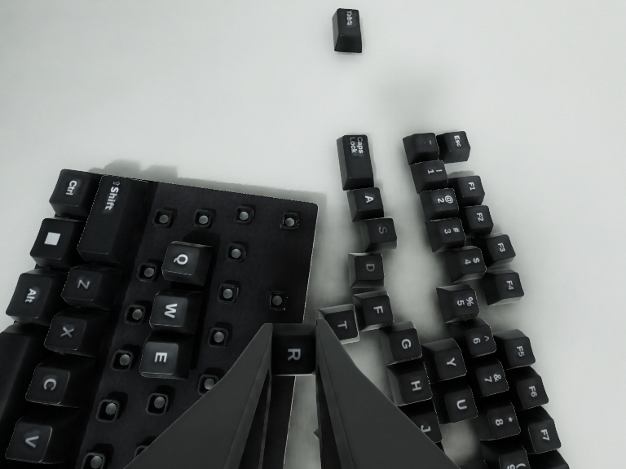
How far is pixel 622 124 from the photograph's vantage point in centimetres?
21.3

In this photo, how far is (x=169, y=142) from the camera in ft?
0.568

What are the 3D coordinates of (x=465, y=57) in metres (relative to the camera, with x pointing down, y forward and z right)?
(-0.123, 0.213, 0.106)

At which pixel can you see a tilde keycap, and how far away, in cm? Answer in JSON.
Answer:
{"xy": [426, 144], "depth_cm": 17.5}

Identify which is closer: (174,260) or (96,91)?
(174,260)

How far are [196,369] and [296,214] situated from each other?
0.082 meters

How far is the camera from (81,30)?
0.186 metres

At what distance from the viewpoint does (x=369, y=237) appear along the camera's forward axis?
0.157 m

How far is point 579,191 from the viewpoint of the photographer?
195 millimetres

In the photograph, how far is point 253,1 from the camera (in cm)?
20.6

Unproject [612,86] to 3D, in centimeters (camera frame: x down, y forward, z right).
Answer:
(-10.7, 22.1, 21.6)

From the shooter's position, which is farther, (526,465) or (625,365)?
(625,365)

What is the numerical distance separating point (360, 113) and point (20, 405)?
215mm

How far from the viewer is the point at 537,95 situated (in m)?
0.211

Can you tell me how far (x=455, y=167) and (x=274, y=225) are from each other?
120 millimetres

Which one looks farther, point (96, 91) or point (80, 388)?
point (96, 91)

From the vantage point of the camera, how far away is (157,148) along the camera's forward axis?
17.2 cm

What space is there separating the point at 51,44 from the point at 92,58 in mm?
25
